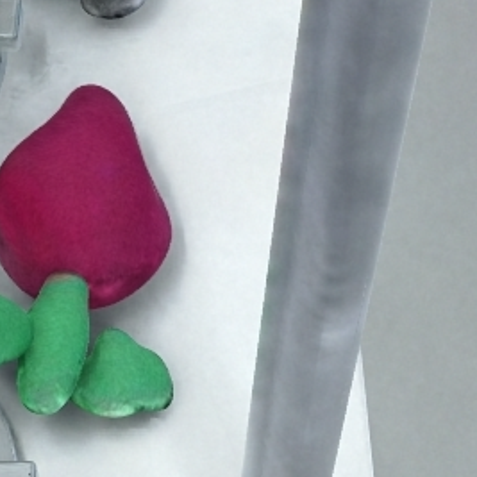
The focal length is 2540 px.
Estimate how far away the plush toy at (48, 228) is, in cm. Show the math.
True span ~ 9.7 cm
Edges: (48, 116), (48, 414)
Span in pixels = 414 - 116 = 298 px
Depth = focal length * true span / span in pixels = 2540 * 9.7 / 298 = 82.7 cm
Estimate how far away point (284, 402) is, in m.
0.640
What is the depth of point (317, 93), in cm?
51.2
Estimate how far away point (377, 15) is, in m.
0.481
